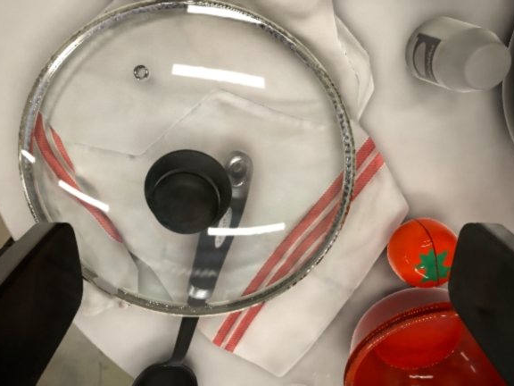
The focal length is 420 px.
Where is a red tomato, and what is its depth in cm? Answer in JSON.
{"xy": [414, 261], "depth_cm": 34.1}
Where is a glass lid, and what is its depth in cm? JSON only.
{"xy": [183, 146], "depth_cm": 28.0}
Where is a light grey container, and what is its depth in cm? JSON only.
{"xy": [428, 57], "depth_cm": 27.4}
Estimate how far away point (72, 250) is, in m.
0.091
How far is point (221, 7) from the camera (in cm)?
26.8
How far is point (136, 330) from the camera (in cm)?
41.7
